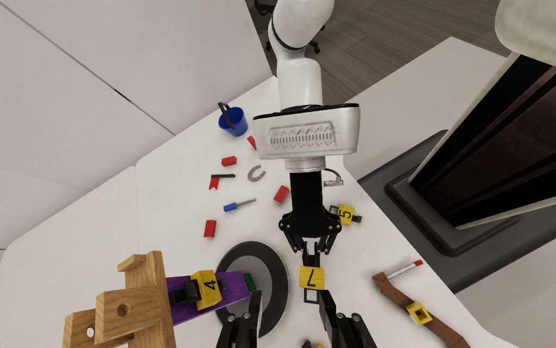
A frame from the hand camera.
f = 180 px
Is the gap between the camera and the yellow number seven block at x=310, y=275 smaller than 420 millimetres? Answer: yes
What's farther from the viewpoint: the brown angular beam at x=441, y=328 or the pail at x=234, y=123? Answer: the pail
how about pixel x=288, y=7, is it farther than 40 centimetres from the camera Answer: no
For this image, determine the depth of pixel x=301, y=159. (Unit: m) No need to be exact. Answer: about 0.23 metres
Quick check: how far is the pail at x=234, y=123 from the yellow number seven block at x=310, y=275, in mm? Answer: about 483 millimetres
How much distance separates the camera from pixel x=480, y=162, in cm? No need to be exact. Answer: about 41 centimetres
